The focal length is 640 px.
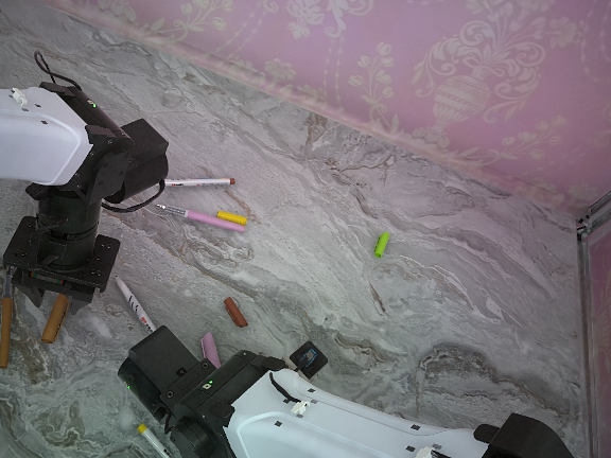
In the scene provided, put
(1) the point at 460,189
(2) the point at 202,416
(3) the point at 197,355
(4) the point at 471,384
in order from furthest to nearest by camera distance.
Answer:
(1) the point at 460,189 → (4) the point at 471,384 → (3) the point at 197,355 → (2) the point at 202,416

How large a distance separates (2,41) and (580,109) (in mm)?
861

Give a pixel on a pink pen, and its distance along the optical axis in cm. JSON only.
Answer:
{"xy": [236, 227], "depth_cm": 86.4}

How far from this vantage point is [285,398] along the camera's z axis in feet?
1.415

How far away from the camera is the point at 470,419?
2.742 feet

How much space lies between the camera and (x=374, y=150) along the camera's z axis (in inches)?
41.08

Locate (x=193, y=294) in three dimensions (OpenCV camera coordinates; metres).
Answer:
(-0.141, 0.082, 0.802)

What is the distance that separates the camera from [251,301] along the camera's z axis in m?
0.823

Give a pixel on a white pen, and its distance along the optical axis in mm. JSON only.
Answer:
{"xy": [177, 182], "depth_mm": 873}

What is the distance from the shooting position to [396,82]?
1011 mm

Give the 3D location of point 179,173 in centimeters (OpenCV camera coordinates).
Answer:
(-17.7, -7.8, 89.4)

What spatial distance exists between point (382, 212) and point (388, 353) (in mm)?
228

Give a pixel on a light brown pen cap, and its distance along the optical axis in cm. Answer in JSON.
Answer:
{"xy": [57, 313], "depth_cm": 71.9}

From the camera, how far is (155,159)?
627 mm

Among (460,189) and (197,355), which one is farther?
(460,189)

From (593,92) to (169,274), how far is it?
2.168 ft

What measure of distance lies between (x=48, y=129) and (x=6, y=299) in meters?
0.339

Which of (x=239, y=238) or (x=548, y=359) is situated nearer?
(x=239, y=238)

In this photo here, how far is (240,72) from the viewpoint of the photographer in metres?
1.041

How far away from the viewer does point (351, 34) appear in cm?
96.0
